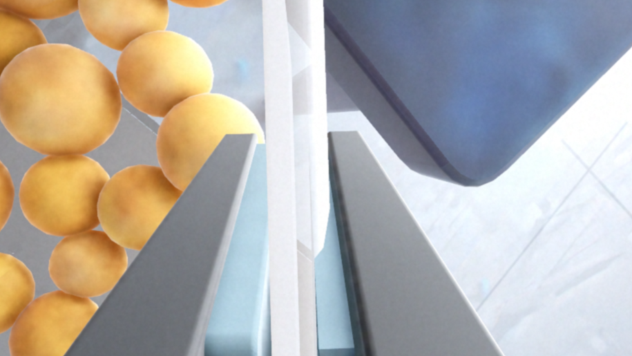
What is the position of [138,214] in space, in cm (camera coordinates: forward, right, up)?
(10.6, -3.7, -0.8)

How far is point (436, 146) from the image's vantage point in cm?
26.9

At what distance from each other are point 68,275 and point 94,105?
0.124 feet

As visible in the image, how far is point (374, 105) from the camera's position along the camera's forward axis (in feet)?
0.939

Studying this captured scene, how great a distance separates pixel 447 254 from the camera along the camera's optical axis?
42.56 inches

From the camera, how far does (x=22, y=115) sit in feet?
0.341

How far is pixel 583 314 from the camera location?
1.188 metres

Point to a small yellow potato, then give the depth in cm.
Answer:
(69, 108), 10.5 cm

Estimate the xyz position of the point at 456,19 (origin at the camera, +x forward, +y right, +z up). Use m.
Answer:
(0.263, 0.074, 0.083)

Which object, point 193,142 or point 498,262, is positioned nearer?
point 193,142

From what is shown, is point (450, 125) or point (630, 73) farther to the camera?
point (630, 73)

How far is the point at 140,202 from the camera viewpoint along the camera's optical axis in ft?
0.348

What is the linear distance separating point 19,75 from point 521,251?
116.2 centimetres

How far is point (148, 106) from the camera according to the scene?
0.362 feet

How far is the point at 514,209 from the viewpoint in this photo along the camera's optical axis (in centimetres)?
110.7

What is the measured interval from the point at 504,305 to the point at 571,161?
35.9 cm

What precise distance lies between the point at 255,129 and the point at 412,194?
962 millimetres

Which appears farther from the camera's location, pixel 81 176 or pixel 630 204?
pixel 630 204
